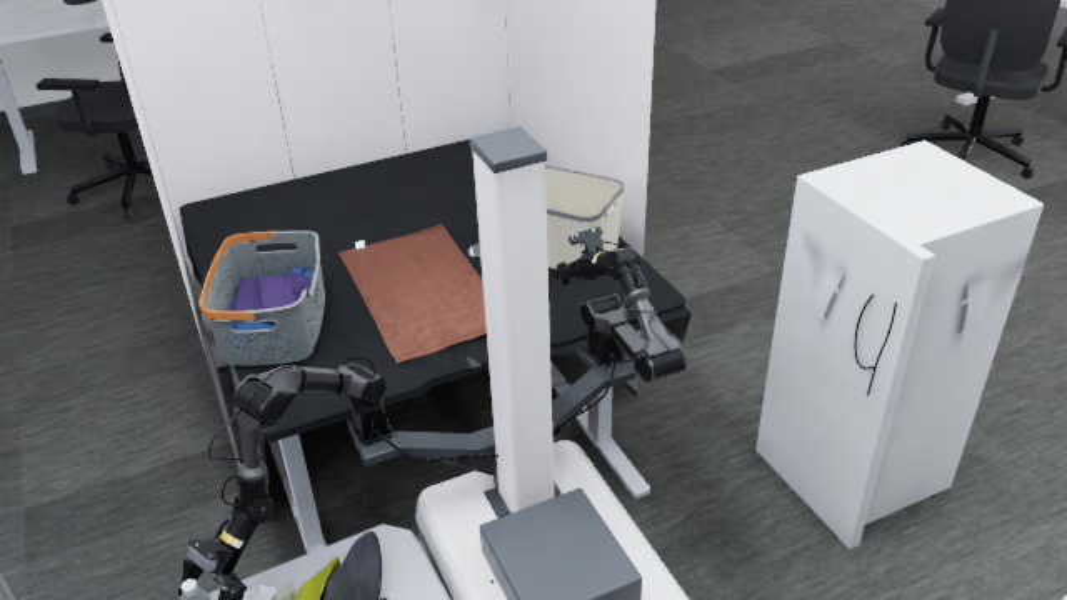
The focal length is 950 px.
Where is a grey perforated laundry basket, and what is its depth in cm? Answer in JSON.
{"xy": [212, 302], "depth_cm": 244.4}
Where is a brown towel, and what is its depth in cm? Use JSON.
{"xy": [440, 310], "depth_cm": 263.5}
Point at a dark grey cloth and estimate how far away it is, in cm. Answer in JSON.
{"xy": [359, 564], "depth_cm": 211.5}
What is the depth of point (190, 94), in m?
3.018
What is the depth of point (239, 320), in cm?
234.3
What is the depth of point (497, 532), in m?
2.105
